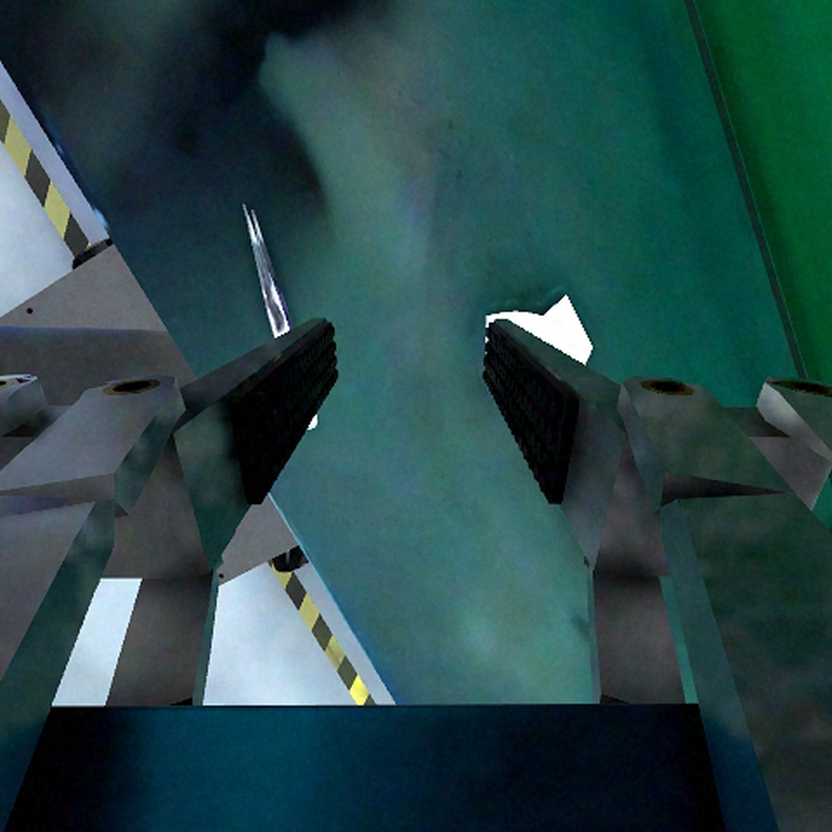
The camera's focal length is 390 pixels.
<question>Lateral offset, tool tip to point (153, 269) in m?</question>
<answer>0.151 left</answer>
<question>teleop check: sideways distance from claw to point (496, 552) in m?</question>
<answer>0.055 right</answer>
<question>Along the approach axis only, how far from the fingertips to the tweezers at (267, 281) in m?</question>
<answer>0.100</answer>
<question>Approach-axis distance from fingertips to point (153, 269), please. I need it in m.</question>
<answer>0.112</answer>
<question>Find the gripper displacement, left-right and up-down in the camera view, that aligns it with the tweezers at (267, 281). I need it in m.</question>
<answer>0.081 left / 0.015 up</answer>
<question>Along the direction of approach, how far does point (496, 552) lie ahead of the tips in m?</question>
<answer>0.074</answer>
<question>Give the up/down error between the gripper's forward axis and point (496, 552), measured in the wrist camera view. I need it in m.</question>
<answer>0.155 down</answer>
